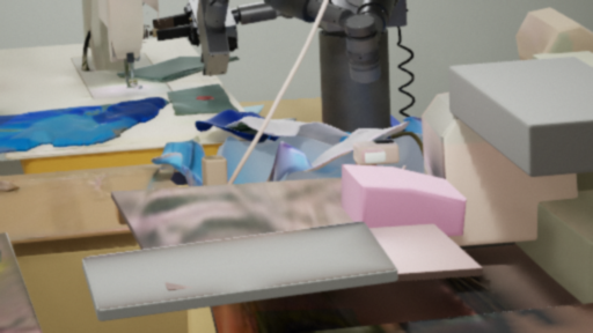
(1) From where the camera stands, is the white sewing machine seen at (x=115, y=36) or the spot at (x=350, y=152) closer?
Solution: spot at (x=350, y=152)
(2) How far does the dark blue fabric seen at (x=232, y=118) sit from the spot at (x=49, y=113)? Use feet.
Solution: 1.4
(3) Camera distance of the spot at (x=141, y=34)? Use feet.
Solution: 16.6
